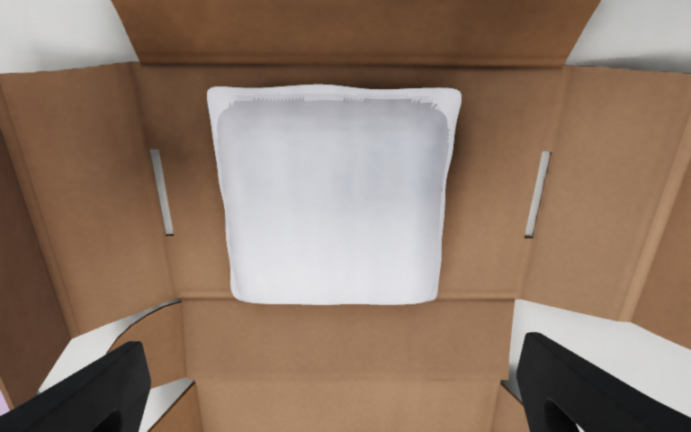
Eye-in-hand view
Prompt: Distance of the spot at (x=14, y=168) from camera < 10 centimeters?
A: No
B: Yes
Response: A

Prompt: How far back from the lens is the spot at (x=250, y=212)?
A: 7.3 centimeters
B: 16.0 centimeters
Response: B

Prompt: What depth does the camera see the spot at (x=112, y=313) at?
A: 8.0 centimeters
B: 28.5 centimeters
C: 18.7 centimeters
D: 12.3 centimeters
Response: C

Prompt: Determine the additional camera distance of the spot at (x=465, y=287) over the spot at (x=42, y=190).
A: 9.5 centimeters
B: 4.6 centimeters
C: 1.1 centimeters
D: 2.3 centimeters
Response: B

Prompt: What is the direct line distance between the spot at (x=14, y=168) and the spot at (x=465, y=287)?
A: 6.3 centimeters
B: 17.1 centimeters
C: 10.4 centimeters
D: 3.8 centimeters
Response: B

